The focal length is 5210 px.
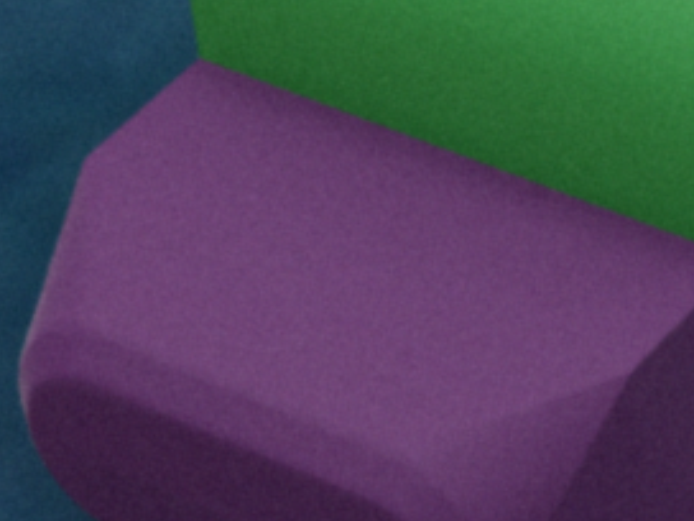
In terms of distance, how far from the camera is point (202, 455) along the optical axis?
0.479 meters

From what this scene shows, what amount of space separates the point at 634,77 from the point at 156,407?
5.3cm

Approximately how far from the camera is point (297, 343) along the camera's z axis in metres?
0.478

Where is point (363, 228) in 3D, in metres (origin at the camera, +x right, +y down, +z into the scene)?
(0.002, -0.003, 0.487)

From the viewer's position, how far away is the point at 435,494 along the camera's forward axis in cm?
46.5

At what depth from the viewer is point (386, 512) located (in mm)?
467

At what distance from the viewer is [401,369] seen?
473mm

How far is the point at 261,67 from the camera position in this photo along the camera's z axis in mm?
505

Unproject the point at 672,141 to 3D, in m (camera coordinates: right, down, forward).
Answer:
(0.030, -0.011, 0.474)

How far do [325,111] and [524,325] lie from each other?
39 millimetres

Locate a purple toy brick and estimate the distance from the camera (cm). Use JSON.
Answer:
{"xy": [345, 361], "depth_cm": 47.5}

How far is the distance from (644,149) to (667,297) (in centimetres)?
1.4

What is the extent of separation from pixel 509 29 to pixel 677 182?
21 mm

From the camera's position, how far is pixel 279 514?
0.477 metres

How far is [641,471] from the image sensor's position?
1.556 feet
